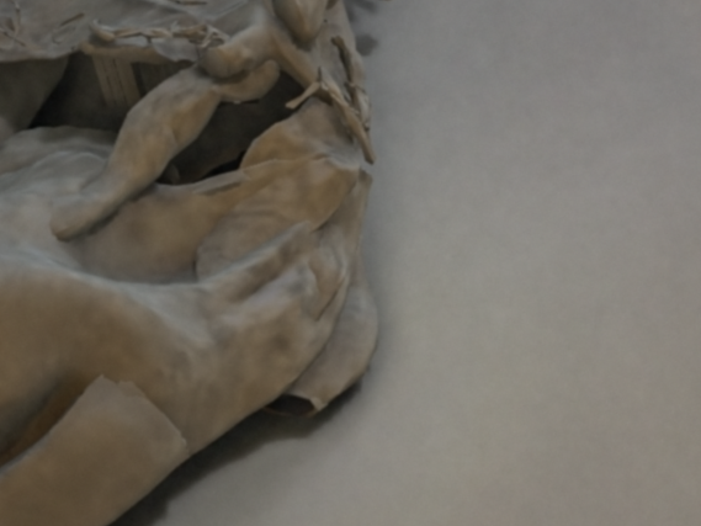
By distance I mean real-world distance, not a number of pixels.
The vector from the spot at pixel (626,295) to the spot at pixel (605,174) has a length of 3.5 centimeters.
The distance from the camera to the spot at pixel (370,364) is 111.0 centimeters.
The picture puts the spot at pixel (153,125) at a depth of 109.3 centimeters.
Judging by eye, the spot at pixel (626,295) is 111.2 centimeters from the camera.
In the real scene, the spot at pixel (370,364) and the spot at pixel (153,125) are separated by 7.5 centimeters, point to point.
